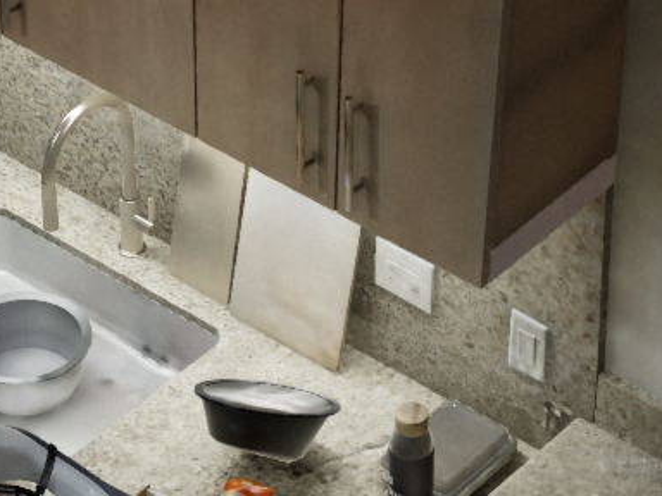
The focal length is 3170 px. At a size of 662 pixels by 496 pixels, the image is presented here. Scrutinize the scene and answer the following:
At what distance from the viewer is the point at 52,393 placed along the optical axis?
5.321 metres

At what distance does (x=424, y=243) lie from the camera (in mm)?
4519

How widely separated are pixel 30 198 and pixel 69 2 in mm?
844

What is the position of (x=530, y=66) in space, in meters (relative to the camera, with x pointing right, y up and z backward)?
(0.272, 0.248, -4.320)

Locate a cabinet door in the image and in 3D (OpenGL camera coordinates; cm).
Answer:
(281, 54), at (-7.0, 27.7, -451.6)

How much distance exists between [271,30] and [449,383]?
0.882 metres

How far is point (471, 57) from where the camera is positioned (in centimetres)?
425.2

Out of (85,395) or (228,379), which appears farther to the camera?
(85,395)

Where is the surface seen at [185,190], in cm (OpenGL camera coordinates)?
(-24.4, 9.7, -530.7)

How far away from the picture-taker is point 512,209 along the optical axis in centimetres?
445.8

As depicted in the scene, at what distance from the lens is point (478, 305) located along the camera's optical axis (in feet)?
16.407

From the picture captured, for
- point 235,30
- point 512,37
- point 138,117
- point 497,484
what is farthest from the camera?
point 138,117

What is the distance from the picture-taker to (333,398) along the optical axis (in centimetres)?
517.7

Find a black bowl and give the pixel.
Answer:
(278, 407)

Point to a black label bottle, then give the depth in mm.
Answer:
[411, 472], 4845 mm

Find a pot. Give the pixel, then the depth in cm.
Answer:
(40,338), 547.5 cm

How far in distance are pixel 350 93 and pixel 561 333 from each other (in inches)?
25.68

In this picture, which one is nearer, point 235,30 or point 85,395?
point 235,30

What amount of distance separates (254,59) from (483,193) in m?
0.420

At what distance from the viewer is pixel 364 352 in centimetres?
526.0

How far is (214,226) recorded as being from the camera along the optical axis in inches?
208.39
